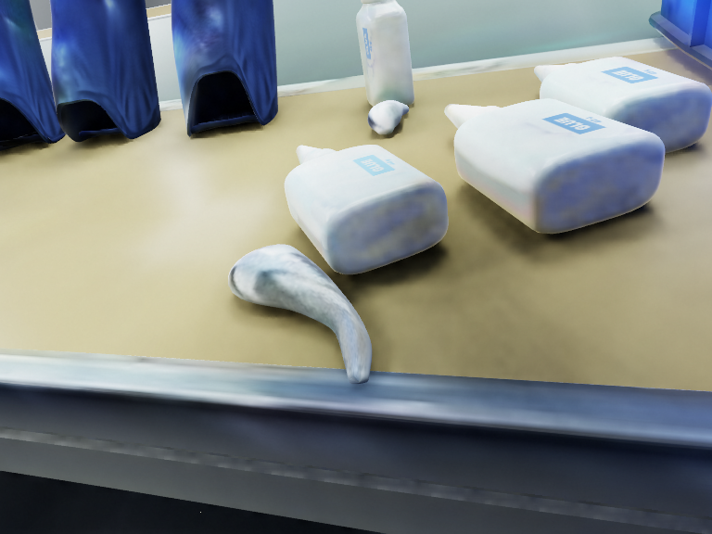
**Is the separation between the white glue bottle at (576, 156) and the camera under 30cm? Return a boolean.**
True

**How far does the spot at pixel (71, 458) lie from the point of view of this shot (cm)?**
22.8cm.

**Which is further into the scene, the spot at pixel (211, 46) or the spot at pixel (312, 476)?**
The spot at pixel (211, 46).

**In terms of distance from the camera, does the spot at pixel (196, 35) exceed the spot at pixel (40, 283)? Return a boolean.**
True

**In the actual world, the spot at pixel (541, 222) is how far from the white glue bottle at (576, 156) (cm)?**
2.9cm.

**Tell me if the spot at pixel (247, 263) is beyond 9cm from the camera. Return a boolean.**
True

